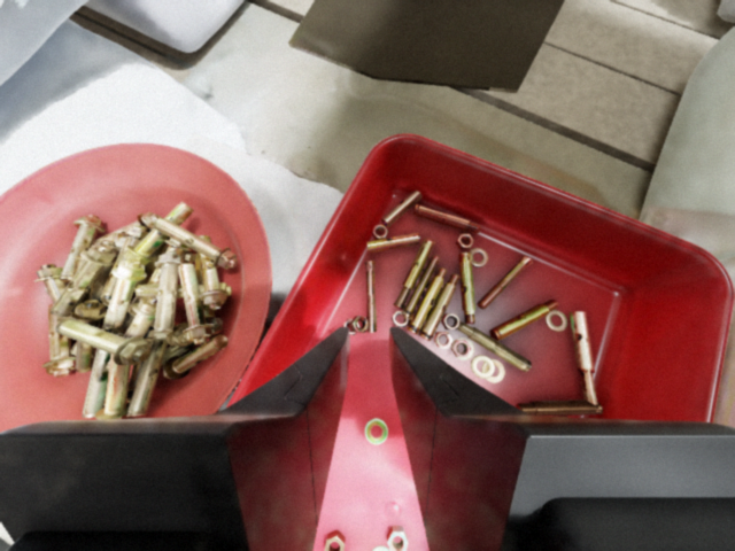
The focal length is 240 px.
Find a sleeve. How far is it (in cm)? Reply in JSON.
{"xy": [386, 218], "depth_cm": 19.0}
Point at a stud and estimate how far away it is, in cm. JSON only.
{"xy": [370, 287], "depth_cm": 18.0}
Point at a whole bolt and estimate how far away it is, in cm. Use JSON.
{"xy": [132, 352], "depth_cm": 13.0}
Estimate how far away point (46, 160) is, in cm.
21.7
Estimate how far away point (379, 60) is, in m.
0.362
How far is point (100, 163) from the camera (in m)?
0.176
